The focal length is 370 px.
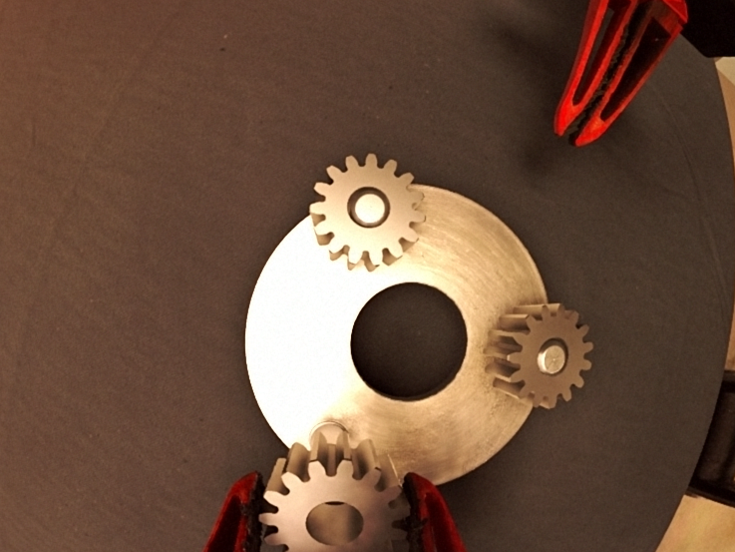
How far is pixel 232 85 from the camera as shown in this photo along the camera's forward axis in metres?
0.17

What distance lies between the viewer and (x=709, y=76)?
208 mm

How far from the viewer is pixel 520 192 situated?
0.17 meters

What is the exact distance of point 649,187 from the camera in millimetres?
184

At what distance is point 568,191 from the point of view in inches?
6.95

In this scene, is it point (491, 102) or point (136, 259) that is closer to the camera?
point (136, 259)

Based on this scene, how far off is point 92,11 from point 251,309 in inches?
9.64

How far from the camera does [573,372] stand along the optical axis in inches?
5.25

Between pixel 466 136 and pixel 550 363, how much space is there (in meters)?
0.11

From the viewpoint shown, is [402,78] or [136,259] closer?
[136,259]

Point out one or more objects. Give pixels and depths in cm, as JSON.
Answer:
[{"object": "silver gear", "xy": [546, 389], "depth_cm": 13.2}]

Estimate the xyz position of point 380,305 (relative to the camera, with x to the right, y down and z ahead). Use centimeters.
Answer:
(0.6, 1.3, 16.2)

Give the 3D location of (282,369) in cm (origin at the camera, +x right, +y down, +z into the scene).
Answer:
(-3.4, 3.9, 14.8)

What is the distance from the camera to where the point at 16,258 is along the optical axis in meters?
0.14

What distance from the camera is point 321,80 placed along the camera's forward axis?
0.557 feet

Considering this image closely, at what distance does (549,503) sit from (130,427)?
21.8 centimetres

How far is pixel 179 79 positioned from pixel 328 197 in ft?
0.40
